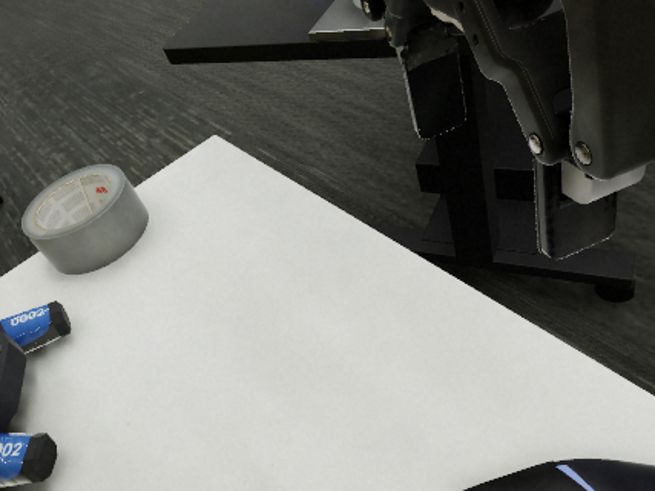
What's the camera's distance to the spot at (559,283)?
About 128.9 cm
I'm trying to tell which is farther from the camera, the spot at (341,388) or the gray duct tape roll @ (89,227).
The gray duct tape roll @ (89,227)
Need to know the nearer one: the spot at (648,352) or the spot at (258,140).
The spot at (648,352)
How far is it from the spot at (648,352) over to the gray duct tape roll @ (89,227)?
About 103.8 cm
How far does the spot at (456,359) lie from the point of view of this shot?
About 37.1 cm
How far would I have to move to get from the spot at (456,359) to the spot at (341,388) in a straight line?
About 7.5 cm
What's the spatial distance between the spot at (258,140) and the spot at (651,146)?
About 198.3 cm
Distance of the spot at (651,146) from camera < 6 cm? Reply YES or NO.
NO
